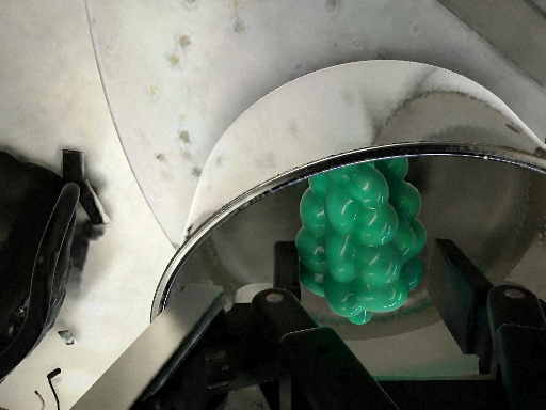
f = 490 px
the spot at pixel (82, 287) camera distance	104.6 centimeters.
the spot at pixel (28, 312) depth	71.3 centimeters.
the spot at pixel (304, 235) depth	15.7 centimeters.
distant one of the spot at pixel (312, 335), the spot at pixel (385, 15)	The spot at pixel (385, 15).
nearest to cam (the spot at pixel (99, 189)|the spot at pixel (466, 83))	The spot at pixel (466, 83).
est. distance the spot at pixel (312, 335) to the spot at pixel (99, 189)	84.7 centimeters.
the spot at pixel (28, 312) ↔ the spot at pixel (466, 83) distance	73.4 centimeters.
